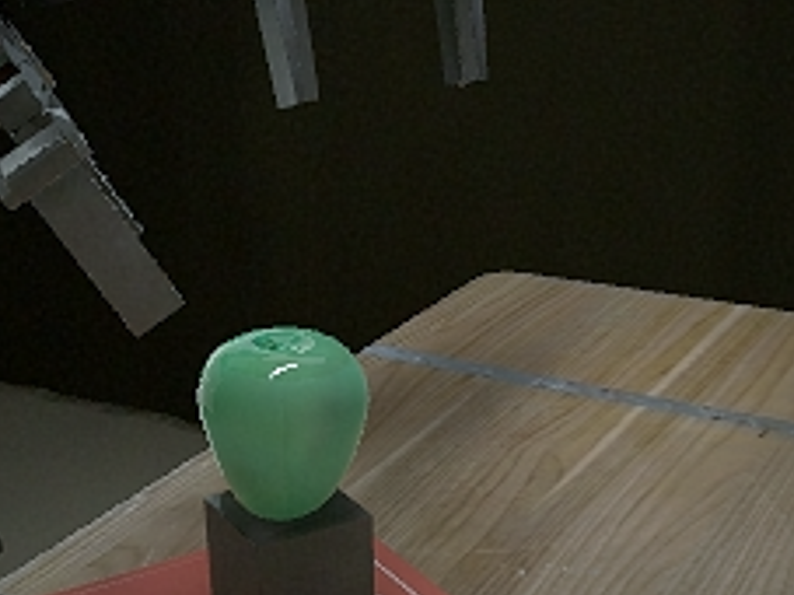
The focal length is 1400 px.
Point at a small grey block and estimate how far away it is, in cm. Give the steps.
Location: (264, 586)
Endpoints: (210, 576), (373, 571)
Apparent size = sqrt((373 - 210)**2 + (576 - 571)**2) = 163 px
True size ~ 7.3 cm
Depth = focal length * true size / apparent size = 1400 * 7.3 / 163 = 62.7 cm
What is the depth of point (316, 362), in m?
0.559
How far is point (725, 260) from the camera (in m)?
2.315
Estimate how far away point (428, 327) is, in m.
1.071
